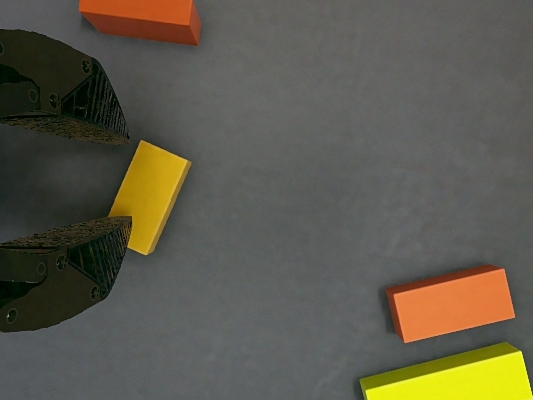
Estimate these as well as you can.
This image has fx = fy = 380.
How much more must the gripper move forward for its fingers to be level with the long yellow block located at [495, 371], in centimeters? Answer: 3.1cm forward.
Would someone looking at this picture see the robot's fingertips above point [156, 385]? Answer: Yes.
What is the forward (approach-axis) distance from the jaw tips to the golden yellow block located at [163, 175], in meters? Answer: Close to 0.016m.
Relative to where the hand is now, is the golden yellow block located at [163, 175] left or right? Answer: I'm going with right.
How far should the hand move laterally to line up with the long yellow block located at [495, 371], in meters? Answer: I'd say 0.199m to the right.
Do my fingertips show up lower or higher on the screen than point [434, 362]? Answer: The fingertips are higher in the camera image.
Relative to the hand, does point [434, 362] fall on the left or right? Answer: Right, judging by the image.
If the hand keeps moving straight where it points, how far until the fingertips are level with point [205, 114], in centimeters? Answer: Roughly 3.4cm ahead of the tips.
